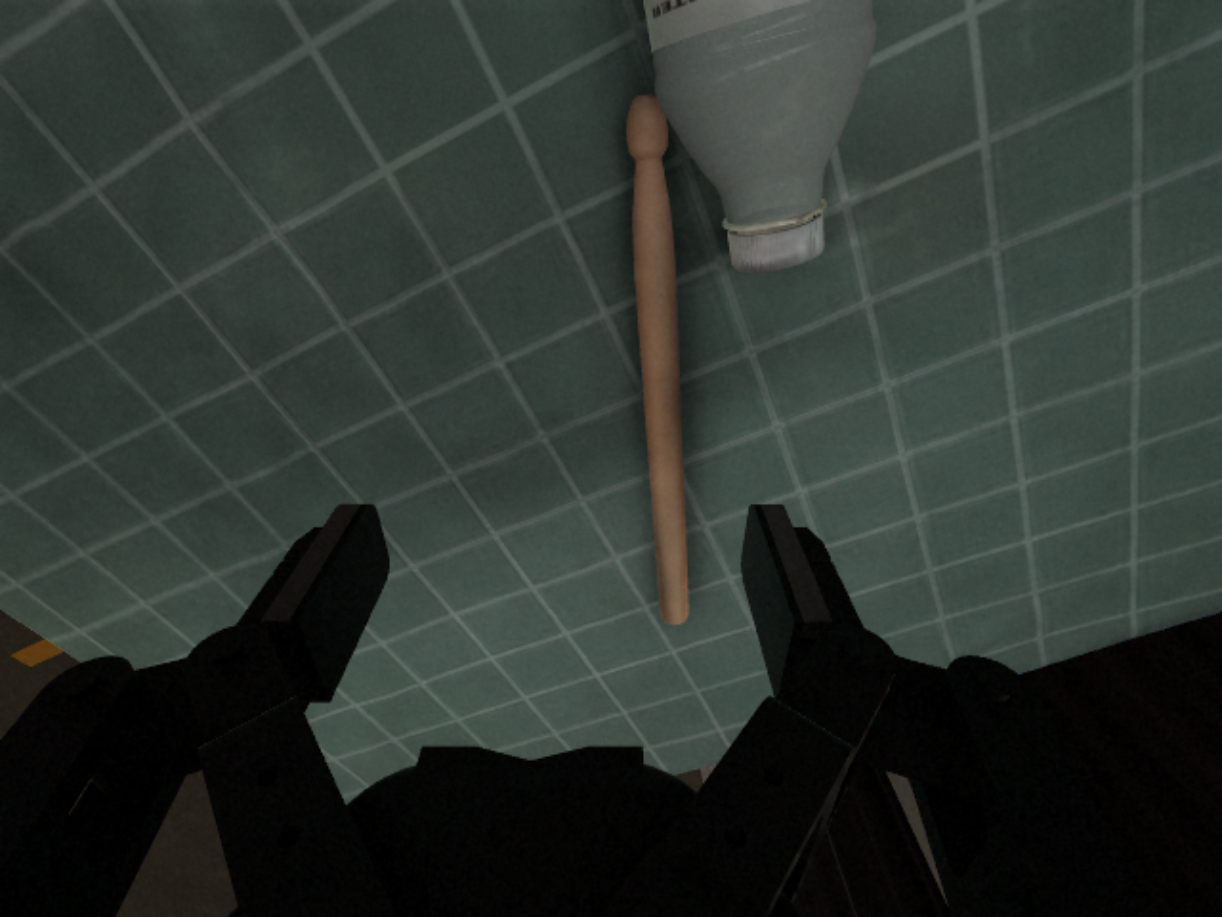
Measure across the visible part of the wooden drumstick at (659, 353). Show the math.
Actual size ≈ 23.0 cm
Opposite edges: (645, 95), (674, 624)
Apparent size = sqrt((674 - 645)^2 + (624 - 95)^2) = 530 px
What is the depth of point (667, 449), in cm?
24.9
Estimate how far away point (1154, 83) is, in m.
0.195
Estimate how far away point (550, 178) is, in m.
0.209
